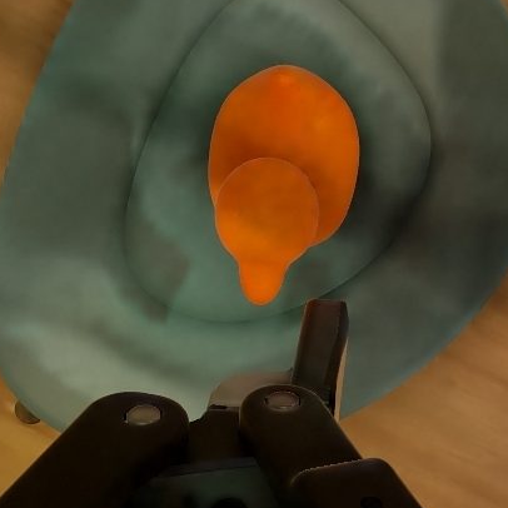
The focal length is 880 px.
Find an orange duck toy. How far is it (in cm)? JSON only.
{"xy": [264, 129], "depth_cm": 20.8}
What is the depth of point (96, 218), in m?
0.233
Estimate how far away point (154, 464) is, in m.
0.109
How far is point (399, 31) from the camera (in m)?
0.215
